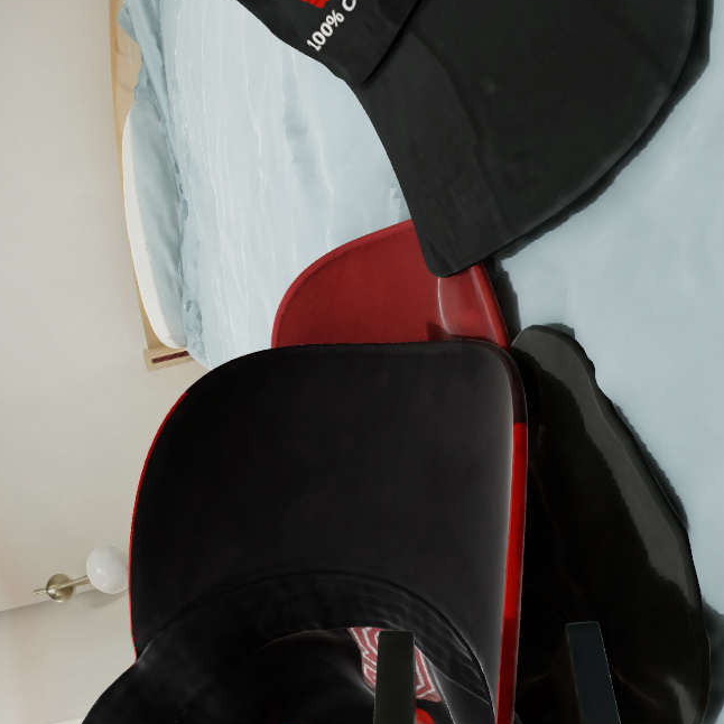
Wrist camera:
Prompt: Could you estimate how far the surface at 631,615 is from the camera? I need it in m. Use a full sentence.
Response: The camera is separated from the surface at 631,615 by 0.114m.

Prompt: What's the camera depth reading for the surface at 546,593? I need it in m. Use a full sentence.
Response: Measured from the camera, the surface at 546,593 is 0.159m away.

Prompt: Determine the distance from the surface at 611,531 to the surface at 520,638. I need it in m. Use a full sentence.
Response: The straight-line distance between the surface at 611,531 and the surface at 520,638 is 0.085m.

Prompt: Need to know the nearer one: the surface at 455,612 or the surface at 168,27. Use a full sentence.
Response: Of the surface at 455,612 and the surface at 168,27, the shallower in depth is the surface at 455,612.

